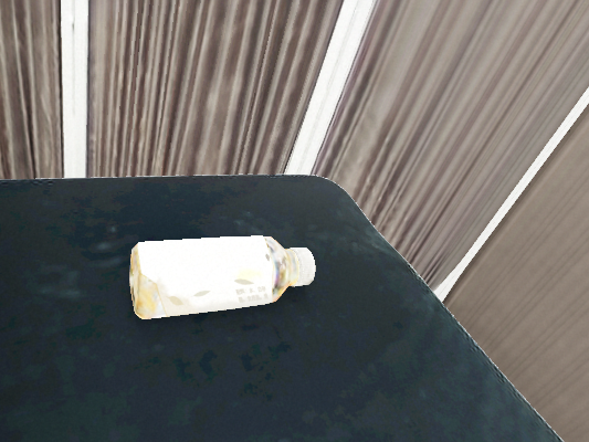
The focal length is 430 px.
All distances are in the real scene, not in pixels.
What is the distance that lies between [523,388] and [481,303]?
0.225 m

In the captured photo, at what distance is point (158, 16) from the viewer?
32.76 inches

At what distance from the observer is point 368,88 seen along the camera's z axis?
836 millimetres

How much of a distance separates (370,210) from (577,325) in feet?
1.694

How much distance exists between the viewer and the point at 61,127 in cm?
99.9

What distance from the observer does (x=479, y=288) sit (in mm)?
1201

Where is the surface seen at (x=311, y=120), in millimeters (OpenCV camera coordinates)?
(33, -200, 860)

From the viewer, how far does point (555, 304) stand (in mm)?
1022

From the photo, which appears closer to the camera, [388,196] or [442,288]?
[388,196]

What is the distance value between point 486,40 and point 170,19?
23.84 inches

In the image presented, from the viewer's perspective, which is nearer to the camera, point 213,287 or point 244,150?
point 213,287

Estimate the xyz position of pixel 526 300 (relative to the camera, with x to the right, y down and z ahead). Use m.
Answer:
(0.570, 0.195, 1.083)

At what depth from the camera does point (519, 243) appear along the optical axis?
109.5 centimetres

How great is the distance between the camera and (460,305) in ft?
4.133

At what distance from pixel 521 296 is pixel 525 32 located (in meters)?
0.620

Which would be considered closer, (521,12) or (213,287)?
(213,287)

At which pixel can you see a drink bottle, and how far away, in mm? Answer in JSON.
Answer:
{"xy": [261, 273], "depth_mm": 406}

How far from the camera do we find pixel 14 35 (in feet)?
2.728
